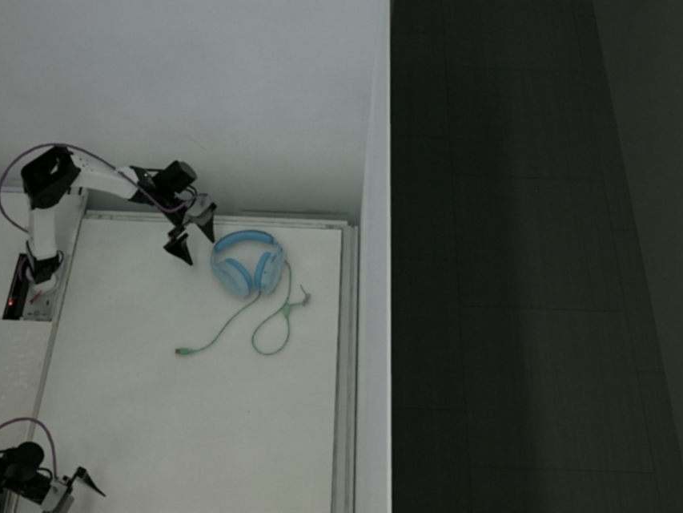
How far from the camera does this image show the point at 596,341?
3.20 m

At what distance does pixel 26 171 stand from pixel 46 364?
0.49 metres

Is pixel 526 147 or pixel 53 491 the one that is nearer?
pixel 53 491

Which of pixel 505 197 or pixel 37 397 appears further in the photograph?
pixel 505 197

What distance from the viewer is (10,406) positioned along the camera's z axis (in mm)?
2134

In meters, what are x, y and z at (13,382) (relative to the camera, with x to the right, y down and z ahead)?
(-0.780, 0.300, 2.168)

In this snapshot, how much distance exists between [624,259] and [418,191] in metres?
0.81

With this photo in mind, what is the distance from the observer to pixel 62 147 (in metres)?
2.04

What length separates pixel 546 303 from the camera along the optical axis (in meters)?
3.28

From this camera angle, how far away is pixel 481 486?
289.1 cm

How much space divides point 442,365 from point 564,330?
0.47m

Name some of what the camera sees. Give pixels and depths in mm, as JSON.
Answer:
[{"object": "light blue headphones", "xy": [267, 281], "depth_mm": 2307}]

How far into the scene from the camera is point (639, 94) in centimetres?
351.2

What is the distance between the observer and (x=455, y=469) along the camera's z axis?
292.0cm

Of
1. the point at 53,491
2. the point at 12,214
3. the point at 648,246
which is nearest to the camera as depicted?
the point at 53,491

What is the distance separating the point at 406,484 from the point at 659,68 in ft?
5.72

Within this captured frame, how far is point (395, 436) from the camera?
297.5cm

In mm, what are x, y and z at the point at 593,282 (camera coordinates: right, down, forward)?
(923, 95, 3338)
